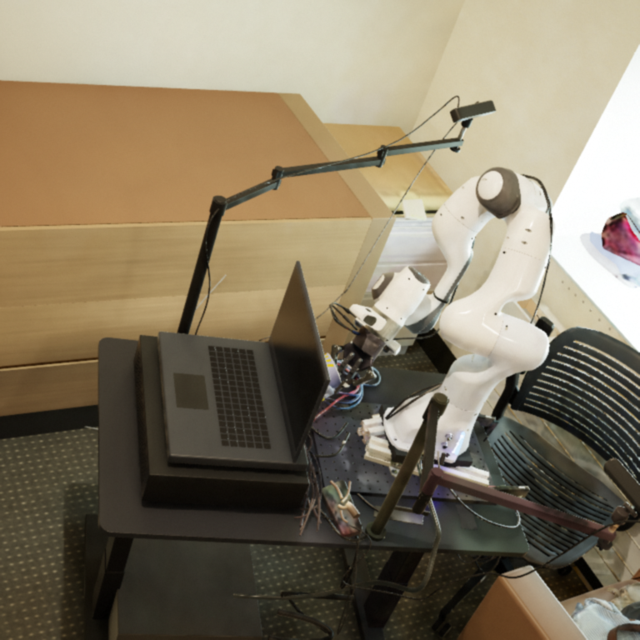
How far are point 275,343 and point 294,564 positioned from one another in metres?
0.965

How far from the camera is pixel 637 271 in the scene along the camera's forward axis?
3.479 metres

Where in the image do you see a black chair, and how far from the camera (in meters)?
(521,395), 3.055 meters

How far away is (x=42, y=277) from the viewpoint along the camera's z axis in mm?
2774

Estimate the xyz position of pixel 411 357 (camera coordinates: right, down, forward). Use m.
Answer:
(0.365, 0.152, 4.067)

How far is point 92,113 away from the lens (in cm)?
317.1

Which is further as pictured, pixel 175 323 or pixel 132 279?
pixel 175 323

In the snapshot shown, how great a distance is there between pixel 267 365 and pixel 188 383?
0.719 feet

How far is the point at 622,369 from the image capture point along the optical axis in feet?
9.691

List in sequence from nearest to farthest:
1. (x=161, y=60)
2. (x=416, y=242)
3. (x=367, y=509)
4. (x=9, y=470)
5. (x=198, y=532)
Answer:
(x=198, y=532) < (x=367, y=509) < (x=9, y=470) < (x=161, y=60) < (x=416, y=242)

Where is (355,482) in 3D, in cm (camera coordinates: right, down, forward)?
(8.4, 38.3, 240.3)

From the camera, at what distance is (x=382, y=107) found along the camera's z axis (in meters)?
3.936

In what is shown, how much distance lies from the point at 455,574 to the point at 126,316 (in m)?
1.335

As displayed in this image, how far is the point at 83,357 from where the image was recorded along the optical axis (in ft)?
10.016

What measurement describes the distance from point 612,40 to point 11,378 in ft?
6.891

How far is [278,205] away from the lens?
3.090 meters

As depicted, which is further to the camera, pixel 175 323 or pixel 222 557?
pixel 175 323

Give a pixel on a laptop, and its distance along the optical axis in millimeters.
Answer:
(208, 387), 2323 millimeters

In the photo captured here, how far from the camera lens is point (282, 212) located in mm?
3064
